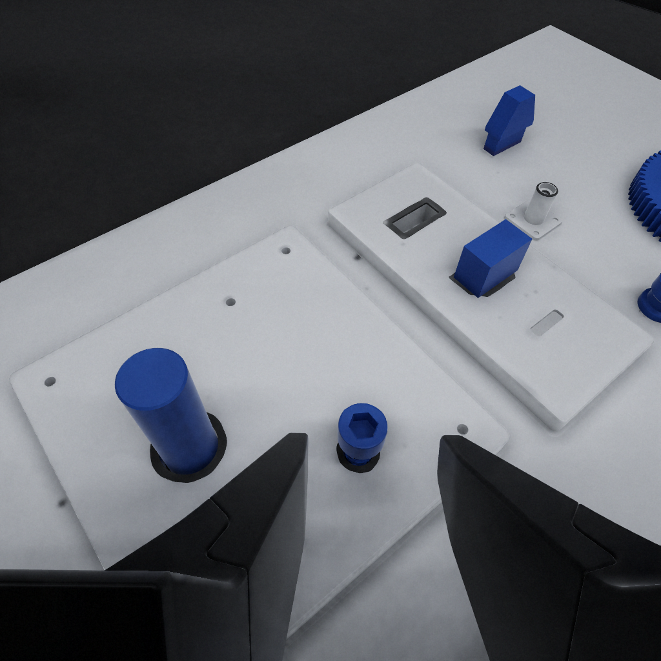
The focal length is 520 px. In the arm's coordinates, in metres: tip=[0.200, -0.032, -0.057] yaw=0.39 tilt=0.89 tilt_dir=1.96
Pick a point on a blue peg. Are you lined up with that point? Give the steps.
Blue peg: pixel (173, 427)
Going straight down, the gripper lands at: (361, 507)
Offset right in the image ≈ -0.047 m
Offset up in the image ≈ 0.010 m
Image right, in the arm's axes = (cos(yaw), sin(yaw)) = (cos(0.39), sin(0.39)) = (0.925, 0.380)
Image up, in the arm's axes = (-sin(yaw), cos(yaw)) = (-0.380, 0.925)
Move = offset right · image right + offset up · image up = -0.047 · (0.925, 0.380) + 0.010 · (-0.380, 0.925) = (-0.047, -0.009) m
Target = tip + move = (0.200, -0.032) + (-0.047, -0.009) = (0.153, -0.041) m
Length of the move = √((-0.047)² + (-0.009)²) = 0.048 m
Lined up (within 0.02 m)? 0.048 ≥ 0.02, so no
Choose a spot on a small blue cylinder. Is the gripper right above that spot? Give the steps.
Small blue cylinder: pixel (367, 419)
Going straight down, the gripper lands at: (361, 507)
Offset right in the image ≈ 0.000 m
Offset up in the image ≈ 0.019 m
Image right, in the arm's axes = (cos(yaw), sin(yaw)) = (cos(0.39), sin(0.39)) = (0.925, 0.380)
Image up, in the arm's axes = (-sin(yaw), cos(yaw)) = (-0.380, 0.925)
Move = offset right · image right + offset up · image up = 0.000 · (0.925, 0.380) + 0.019 · (-0.380, 0.925) = (-0.007, 0.018) m
Target = tip + move = (0.200, -0.032) + (-0.007, 0.018) = (0.193, -0.014) m
Length of the move = √((-0.007)² + 0.018²) = 0.019 m
Lined up (within 0.02 m)? 0.019 < 0.02, so yes
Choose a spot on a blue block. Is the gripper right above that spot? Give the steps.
Blue block: pixel (505, 254)
Going straight down, the gripper lands at: (361, 507)
Offset right in the image ≈ 0.048 m
Offset up in the image ≈ 0.078 m
Image right, in the arm's axes = (cos(yaw), sin(yaw)) = (cos(0.39), sin(0.39)) = (0.925, 0.380)
Image up, in the arm's axes = (-sin(yaw), cos(yaw)) = (-0.380, 0.925)
Move = offset right · image right + offset up · image up = 0.048 · (0.925, 0.380) + 0.078 · (-0.380, 0.925) = (0.015, 0.090) m
Target = tip + move = (0.200, -0.032) + (0.015, 0.090) = (0.215, 0.058) m
Length of the move = √(0.015² + 0.090²) = 0.091 m
Lined up (within 0.02 m)? 0.091 ≥ 0.02, so no
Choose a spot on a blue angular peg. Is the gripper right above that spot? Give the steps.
Blue angular peg: pixel (503, 121)
Going straight down, the gripper lands at: (361, 507)
Offset right in the image ≈ 0.065 m
Offset up in the image ≈ 0.164 m
Image right, in the arm's axes = (cos(yaw), sin(yaw)) = (cos(0.39), sin(0.39)) = (0.925, 0.380)
Image up, in the arm's axes = (-sin(yaw), cos(yaw)) = (-0.380, 0.925)
Move = offset right · image right + offset up · image up = 0.065 · (0.925, 0.380) + 0.164 · (-0.380, 0.925) = (-0.002, 0.176) m
Target = tip + move = (0.200, -0.032) + (-0.002, 0.176) = (0.198, 0.144) m
Length of the move = √((-0.002)² + 0.176²) = 0.176 m
Lined up (within 0.02 m)? 0.176 ≥ 0.02, so no
